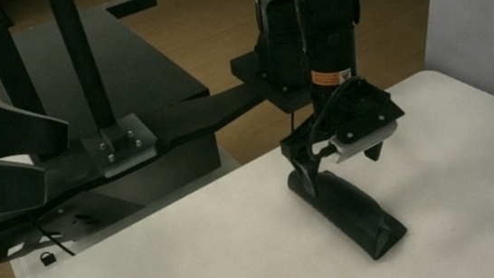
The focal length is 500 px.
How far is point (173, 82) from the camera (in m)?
1.020
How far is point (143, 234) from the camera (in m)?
0.727
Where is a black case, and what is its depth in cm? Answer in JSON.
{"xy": [383, 229], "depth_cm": 63.1}
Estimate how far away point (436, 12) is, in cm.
92.1
